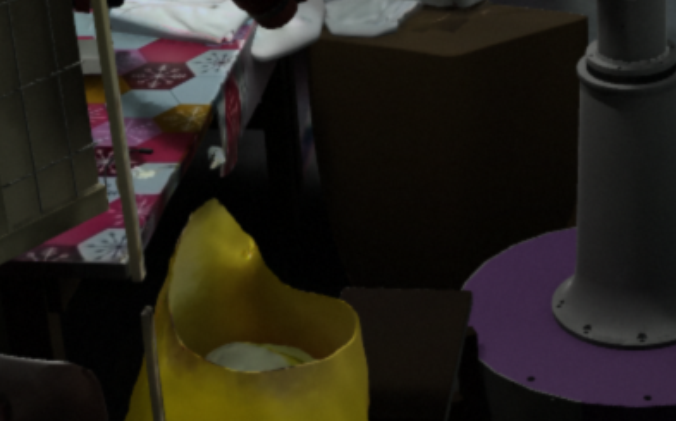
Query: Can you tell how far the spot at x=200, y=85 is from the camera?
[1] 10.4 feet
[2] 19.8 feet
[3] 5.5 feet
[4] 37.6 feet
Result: [1]
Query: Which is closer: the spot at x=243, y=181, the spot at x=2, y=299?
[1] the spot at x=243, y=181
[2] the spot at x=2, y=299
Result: [2]
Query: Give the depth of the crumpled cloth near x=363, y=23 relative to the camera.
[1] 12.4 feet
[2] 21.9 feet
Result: [1]
